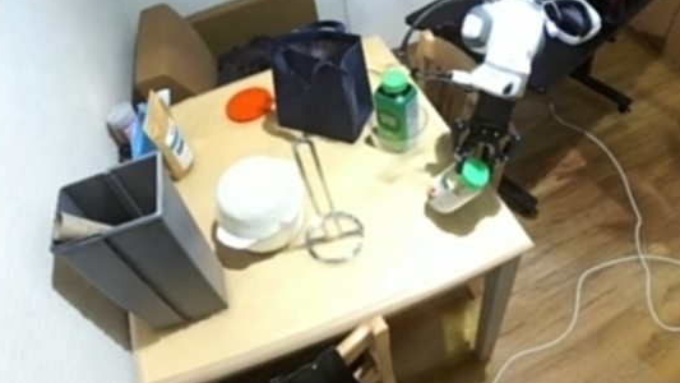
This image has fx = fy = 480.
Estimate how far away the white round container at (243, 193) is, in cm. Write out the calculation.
Real span ≈ 19.2 cm
Opposite edges: (223, 230), (286, 168)
Span in the image = √((286 - 223)² + (230 - 168)²) = 88 px
Distance from the camera = focal length × real span / span in the image = 480 × 19.2 / 88 = 104.7 cm
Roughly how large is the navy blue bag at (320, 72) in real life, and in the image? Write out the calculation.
Real span ≈ 31.5 cm
Opposite edges: (313, 21), (329, 139)
Span in the image = √((329 - 313)² + (139 - 21)²) = 119 px
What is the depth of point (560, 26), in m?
1.582
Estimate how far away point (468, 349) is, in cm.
159.0
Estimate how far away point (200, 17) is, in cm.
195.1
